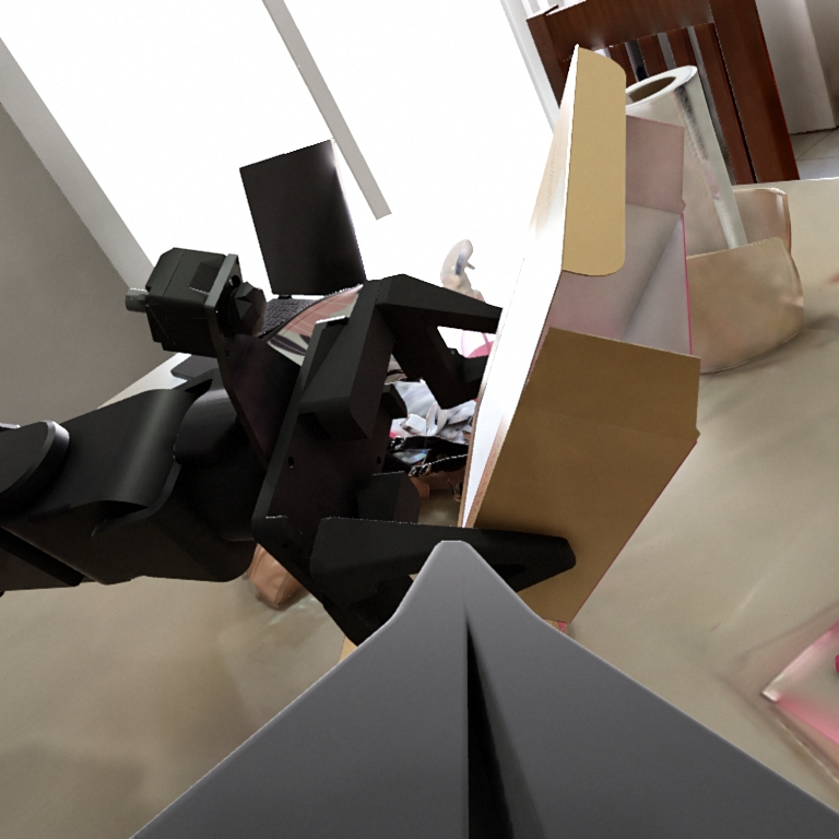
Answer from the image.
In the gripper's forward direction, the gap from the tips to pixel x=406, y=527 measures 12 cm.
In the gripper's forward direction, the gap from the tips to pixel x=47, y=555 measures 23 cm.
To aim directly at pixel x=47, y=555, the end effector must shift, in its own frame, down.
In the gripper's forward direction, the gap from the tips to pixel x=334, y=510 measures 17 cm.
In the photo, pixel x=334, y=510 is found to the left of the gripper.
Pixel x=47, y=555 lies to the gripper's left.
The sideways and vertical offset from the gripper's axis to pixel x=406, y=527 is 1 cm left and 7 cm down.
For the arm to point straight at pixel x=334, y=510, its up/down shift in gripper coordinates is 10 cm down.
